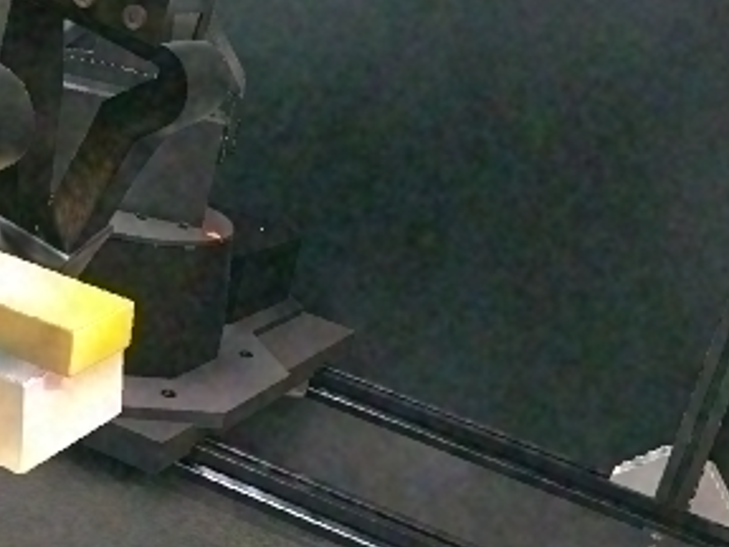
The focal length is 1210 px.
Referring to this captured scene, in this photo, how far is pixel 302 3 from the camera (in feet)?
2.659

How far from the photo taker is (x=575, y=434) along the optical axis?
767 millimetres

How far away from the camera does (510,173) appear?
0.742 metres

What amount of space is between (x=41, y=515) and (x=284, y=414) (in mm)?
220

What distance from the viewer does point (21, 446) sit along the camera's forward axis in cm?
23.3

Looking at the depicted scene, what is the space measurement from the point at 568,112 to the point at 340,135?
0.166m

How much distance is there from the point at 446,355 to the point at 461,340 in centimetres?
1.6

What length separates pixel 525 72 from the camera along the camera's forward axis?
2.366 feet

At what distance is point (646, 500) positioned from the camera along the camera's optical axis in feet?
2.296

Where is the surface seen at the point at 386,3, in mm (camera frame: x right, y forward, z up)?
(13, 785, 171)

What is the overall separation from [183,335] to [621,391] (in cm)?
28.2

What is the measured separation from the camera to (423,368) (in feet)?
2.664

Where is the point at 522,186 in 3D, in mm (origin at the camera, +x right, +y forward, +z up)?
(96, 741, 52)

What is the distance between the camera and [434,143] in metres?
0.768

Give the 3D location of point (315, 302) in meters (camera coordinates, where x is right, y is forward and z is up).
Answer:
(-0.035, 0.867, -0.021)

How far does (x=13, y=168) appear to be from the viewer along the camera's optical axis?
0.270 meters
